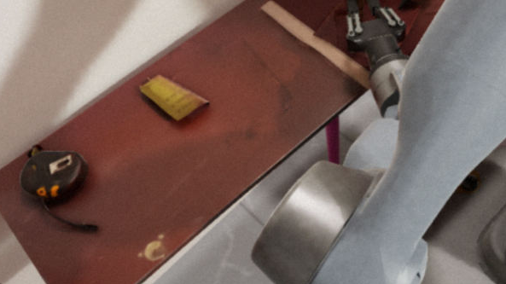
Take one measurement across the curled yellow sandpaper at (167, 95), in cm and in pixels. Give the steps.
Real span ≈ 10.0 cm
Endpoints: (146, 83), (198, 114)
Span in pixels = sqrt((198 - 146)^2 + (114 - 83)^2) = 61 px
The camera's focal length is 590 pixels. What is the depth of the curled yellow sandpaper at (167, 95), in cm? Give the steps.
Depth = focal length * real span / span in pixels = 590 * 10.0 / 61 = 96.7 cm
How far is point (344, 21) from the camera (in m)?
1.013
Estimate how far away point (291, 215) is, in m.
0.401
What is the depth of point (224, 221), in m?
1.554
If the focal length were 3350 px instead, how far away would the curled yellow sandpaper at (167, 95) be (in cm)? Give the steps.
Depth = focal length * real span / span in pixels = 3350 * 10.0 / 61 = 549.2 cm
